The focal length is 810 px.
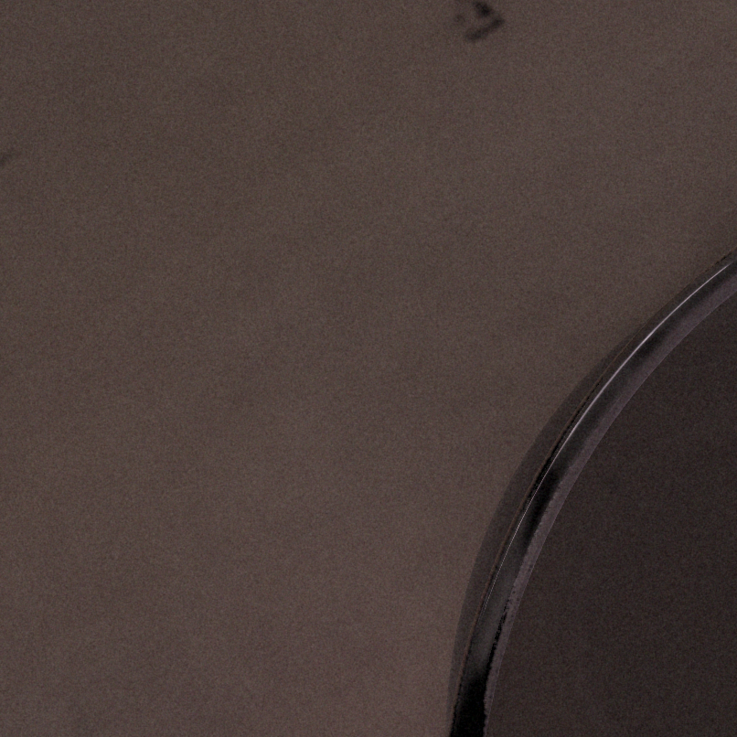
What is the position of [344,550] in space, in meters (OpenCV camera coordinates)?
(-0.006, 0.044, 0.198)

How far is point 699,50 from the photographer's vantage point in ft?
0.708

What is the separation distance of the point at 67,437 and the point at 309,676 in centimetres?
8.0

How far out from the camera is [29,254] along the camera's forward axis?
6.99 inches

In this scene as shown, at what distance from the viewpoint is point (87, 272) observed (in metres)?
0.180

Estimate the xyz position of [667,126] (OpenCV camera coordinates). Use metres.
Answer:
(0.080, -0.065, 0.214)

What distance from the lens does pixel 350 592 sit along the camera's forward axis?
19.9 cm

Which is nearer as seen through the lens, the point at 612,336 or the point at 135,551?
the point at 135,551

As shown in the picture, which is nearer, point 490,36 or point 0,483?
point 0,483

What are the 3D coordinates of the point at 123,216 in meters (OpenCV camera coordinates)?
(-0.053, -0.033, 0.182)

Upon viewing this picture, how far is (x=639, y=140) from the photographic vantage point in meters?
0.213

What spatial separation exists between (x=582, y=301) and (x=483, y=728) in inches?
4.71

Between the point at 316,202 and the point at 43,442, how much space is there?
8.1 centimetres

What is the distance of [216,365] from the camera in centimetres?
18.8

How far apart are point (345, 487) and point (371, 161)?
0.079m

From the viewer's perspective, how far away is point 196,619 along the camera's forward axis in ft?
0.623

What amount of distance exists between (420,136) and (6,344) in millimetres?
105

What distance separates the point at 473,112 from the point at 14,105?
0.104 meters

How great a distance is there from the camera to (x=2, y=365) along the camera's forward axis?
0.581 ft

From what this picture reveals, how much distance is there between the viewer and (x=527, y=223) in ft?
0.674

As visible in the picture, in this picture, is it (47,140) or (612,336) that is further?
(612,336)
